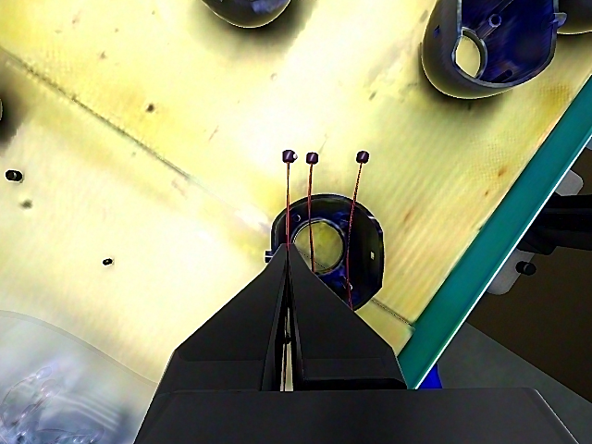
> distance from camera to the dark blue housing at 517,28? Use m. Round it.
~0.13 m
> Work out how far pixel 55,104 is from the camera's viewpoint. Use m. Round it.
~0.14 m
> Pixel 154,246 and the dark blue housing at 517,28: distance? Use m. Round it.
~0.26 m
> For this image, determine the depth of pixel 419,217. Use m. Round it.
~0.15 m
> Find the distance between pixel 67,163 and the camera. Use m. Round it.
~0.14 m
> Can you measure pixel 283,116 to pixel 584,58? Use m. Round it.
~0.20 m
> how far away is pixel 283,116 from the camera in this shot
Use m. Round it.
~0.14 m
